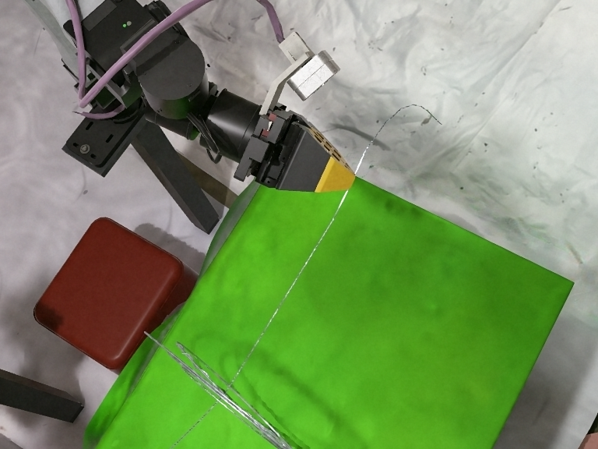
The real-world distance between pixel column 378, row 276 and pixel column 212, row 393 is approximately twenty-seven centimetres.
The real-world distance between pixel column 521, row 377 and pixel column 506, row 306 is approximately nine centimetres.
The real-world distance between pixel column 511, row 341 and pixel column 85, row 235 is approximately seventy-eight centimetres.
In camera coordinates, pixel column 506, row 306 has a depth of one hundred five centimetres.
The distance between the lens and pixel column 212, row 393 is one hundred six centimetres.
Measured from the camera, the closer of pixel column 378, row 276 and pixel column 119, row 79 is pixel column 119, row 79.
Measured from the camera, pixel column 85, row 235 is one hundred forty-four centimetres away.
